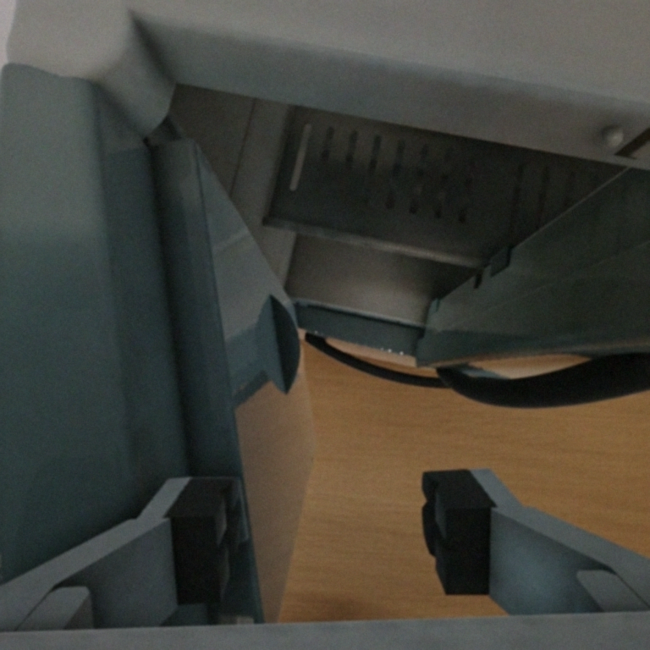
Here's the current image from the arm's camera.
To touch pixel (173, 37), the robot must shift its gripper 0.041 metres left, 0.115 metres up and 0.024 metres forward.
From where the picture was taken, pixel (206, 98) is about 0.159 metres away.
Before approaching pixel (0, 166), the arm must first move 0.077 metres left and 0.078 metres up.
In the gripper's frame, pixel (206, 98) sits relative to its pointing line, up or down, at 0.127 metres up.
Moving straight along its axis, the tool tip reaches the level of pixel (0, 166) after 0.008 metres.
